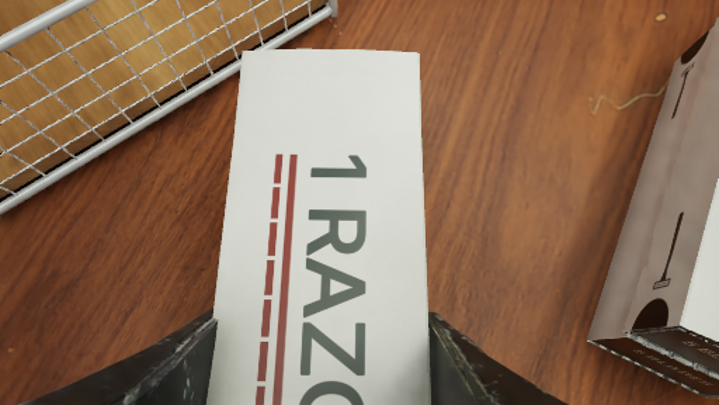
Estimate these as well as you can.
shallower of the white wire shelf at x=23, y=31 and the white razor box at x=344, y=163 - the white razor box
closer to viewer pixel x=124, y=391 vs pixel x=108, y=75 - pixel x=124, y=391
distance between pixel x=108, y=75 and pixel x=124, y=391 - 19.8 cm
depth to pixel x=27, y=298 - 22.1 cm
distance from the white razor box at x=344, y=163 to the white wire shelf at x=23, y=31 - 12.0 cm
